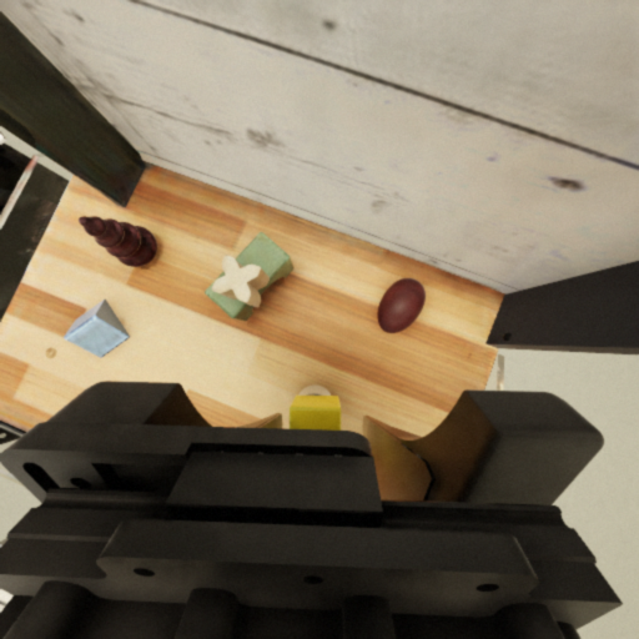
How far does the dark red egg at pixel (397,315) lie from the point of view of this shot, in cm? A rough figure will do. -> 18 centimetres
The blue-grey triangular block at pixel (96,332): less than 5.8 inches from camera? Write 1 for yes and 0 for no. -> 0
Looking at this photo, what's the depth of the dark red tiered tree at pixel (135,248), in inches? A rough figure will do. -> 7 inches
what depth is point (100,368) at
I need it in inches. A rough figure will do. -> 8 inches
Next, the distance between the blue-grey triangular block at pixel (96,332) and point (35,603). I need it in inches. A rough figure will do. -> 8 inches
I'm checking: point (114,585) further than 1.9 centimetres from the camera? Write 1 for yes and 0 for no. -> 1
